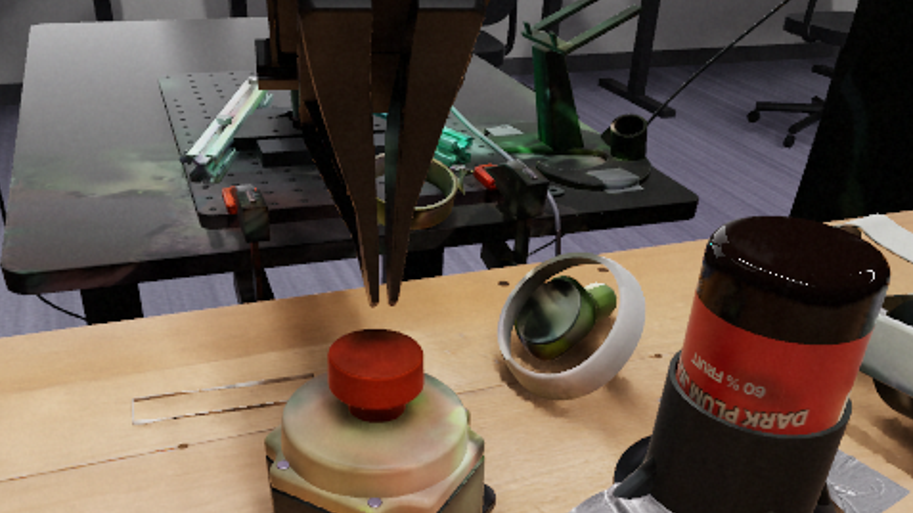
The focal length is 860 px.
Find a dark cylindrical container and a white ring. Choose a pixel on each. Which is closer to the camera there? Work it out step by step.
Dark cylindrical container: at (793, 318), depth ≈ 32.6 cm
White ring: at (540, 322), depth ≈ 51.2 cm
Depths: 32.6 < 51.2
Closer to the camera: dark cylindrical container
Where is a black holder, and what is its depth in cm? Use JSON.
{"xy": [697, 469], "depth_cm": 37.6}
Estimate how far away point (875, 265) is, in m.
0.332
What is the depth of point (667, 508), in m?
0.398
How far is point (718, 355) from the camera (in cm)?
35.1
